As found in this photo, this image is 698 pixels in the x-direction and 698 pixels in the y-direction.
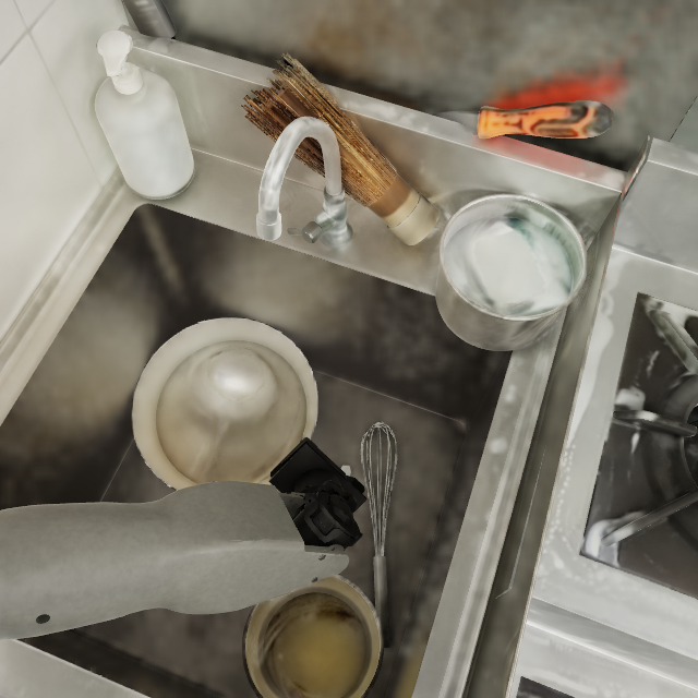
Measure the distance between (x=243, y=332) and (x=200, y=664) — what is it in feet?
1.617

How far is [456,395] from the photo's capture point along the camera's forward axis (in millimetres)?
1061

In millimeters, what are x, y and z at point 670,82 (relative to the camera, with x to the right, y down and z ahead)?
(295, -245, 635)

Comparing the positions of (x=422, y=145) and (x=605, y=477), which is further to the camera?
(x=422, y=145)

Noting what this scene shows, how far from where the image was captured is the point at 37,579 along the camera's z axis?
0.535 meters

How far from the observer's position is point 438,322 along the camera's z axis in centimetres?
89.1

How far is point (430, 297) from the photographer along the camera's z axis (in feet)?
2.778

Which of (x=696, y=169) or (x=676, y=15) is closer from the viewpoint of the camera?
(x=676, y=15)

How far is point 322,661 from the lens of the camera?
960 mm

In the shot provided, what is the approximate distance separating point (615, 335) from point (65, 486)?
73.6 cm

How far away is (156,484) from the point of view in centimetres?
108.2

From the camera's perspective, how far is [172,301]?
109.3cm

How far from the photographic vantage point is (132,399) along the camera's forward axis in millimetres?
1052

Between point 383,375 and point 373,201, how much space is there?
0.363 m

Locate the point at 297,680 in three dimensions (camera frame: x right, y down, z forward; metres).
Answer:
(-0.071, 0.455, 0.949)

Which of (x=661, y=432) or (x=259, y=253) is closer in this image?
(x=661, y=432)

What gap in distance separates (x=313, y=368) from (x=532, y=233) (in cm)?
48.5
